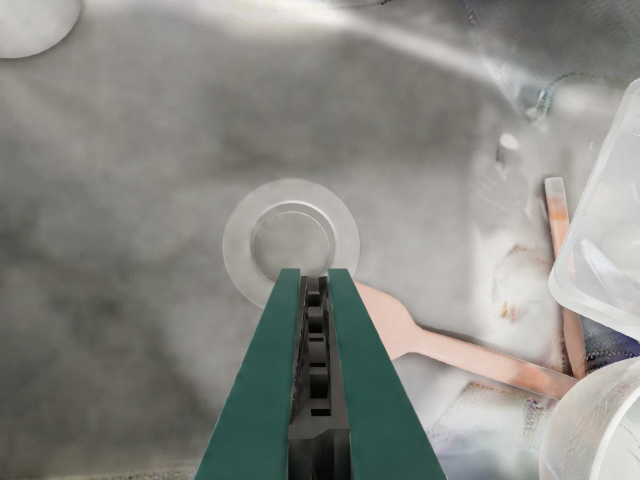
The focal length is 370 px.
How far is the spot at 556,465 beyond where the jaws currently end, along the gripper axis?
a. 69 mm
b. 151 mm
a. 69 mm
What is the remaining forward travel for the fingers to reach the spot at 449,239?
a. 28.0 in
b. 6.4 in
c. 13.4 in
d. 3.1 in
b. 6.4 in
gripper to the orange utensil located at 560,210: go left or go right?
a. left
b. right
b. right
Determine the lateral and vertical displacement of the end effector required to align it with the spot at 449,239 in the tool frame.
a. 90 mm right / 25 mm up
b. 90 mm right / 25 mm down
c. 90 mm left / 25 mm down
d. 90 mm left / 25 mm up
b. 90 mm right / 25 mm down
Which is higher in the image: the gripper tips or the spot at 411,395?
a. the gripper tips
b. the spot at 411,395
a. the gripper tips
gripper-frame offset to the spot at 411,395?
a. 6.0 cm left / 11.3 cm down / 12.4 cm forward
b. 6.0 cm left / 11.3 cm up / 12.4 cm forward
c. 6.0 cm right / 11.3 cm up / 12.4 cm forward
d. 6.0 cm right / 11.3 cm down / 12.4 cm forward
d. 6.0 cm right / 11.3 cm down / 12.4 cm forward
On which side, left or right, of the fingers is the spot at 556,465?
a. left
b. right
b. right
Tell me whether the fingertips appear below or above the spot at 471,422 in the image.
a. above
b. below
a. above
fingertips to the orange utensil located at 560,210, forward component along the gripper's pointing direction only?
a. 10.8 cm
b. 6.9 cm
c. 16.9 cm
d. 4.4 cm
c. 16.9 cm
